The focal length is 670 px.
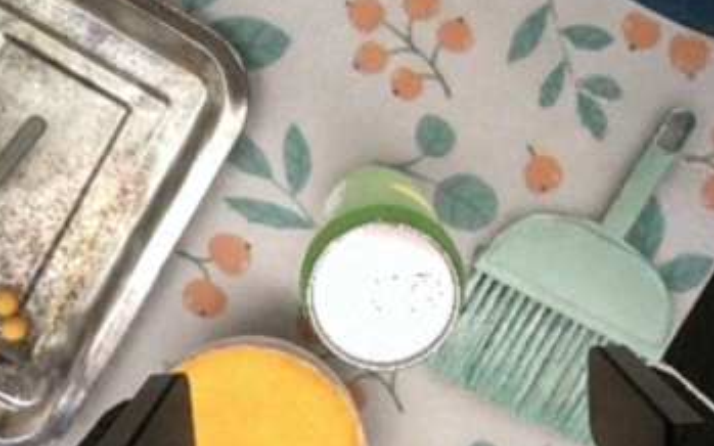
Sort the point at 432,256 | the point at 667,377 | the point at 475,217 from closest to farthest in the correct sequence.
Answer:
the point at 667,377, the point at 432,256, the point at 475,217

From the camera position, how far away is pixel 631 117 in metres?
0.352

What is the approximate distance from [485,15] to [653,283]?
0.556 feet

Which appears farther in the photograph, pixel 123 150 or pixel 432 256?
pixel 123 150

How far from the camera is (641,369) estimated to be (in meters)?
0.127

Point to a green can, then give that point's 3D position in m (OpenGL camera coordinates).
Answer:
[375,281], at (0.006, -0.019, -0.223)

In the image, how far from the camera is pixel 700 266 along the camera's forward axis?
365 mm

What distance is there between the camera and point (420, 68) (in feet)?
1.147

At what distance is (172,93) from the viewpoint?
13.78 inches

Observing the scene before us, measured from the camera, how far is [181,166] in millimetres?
349

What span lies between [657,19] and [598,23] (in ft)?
0.103

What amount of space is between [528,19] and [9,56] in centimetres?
26.9

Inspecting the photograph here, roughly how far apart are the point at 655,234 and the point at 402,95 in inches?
6.21

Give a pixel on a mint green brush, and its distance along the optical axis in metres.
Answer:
(524, 248), 0.357 metres

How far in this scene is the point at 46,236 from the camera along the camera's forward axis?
0.365m

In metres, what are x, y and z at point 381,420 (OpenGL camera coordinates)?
(0.015, -0.111, -0.385)

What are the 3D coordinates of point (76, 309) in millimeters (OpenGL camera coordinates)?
(-151, -47, -373)

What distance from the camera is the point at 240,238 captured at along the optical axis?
1.201 ft
